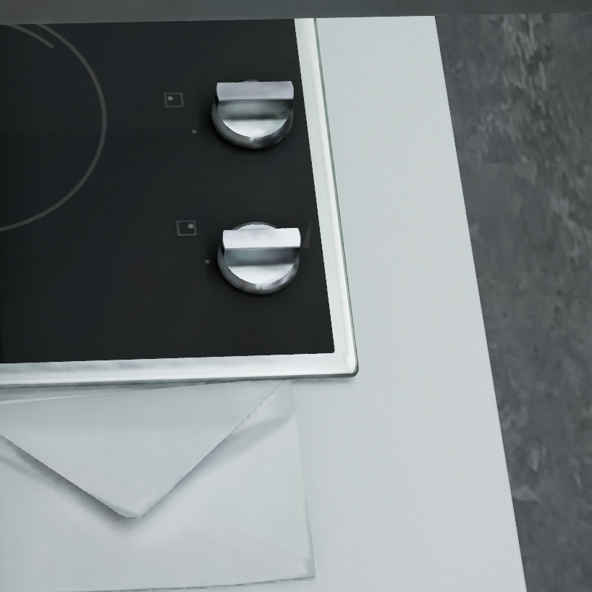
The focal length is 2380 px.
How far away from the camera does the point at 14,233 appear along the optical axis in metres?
1.188

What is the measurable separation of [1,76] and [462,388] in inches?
11.46

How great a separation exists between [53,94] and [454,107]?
1.145 meters

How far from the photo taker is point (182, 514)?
3.681 feet

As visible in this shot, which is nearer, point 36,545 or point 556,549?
point 36,545

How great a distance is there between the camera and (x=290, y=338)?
3.842 feet

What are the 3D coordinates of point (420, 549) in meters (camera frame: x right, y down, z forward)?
(0.059, 0.120, 1.127)

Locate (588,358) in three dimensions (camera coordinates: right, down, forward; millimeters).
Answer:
(272, 58, 2207)

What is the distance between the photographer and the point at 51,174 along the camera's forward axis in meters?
1.208

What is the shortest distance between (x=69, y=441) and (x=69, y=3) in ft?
1.936

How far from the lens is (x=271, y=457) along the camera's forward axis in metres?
1.141

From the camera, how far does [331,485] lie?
1.140 m

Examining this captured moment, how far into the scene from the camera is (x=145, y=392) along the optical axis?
1152 mm

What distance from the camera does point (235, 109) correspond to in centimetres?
121.6

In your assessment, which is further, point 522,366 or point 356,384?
point 522,366

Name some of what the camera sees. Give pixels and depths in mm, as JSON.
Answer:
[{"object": "hob knob", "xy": [254, 255], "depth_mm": 1176}, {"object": "white paper", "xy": [82, 507], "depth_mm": 1119}]

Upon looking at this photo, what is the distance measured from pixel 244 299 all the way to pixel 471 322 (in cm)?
11.5
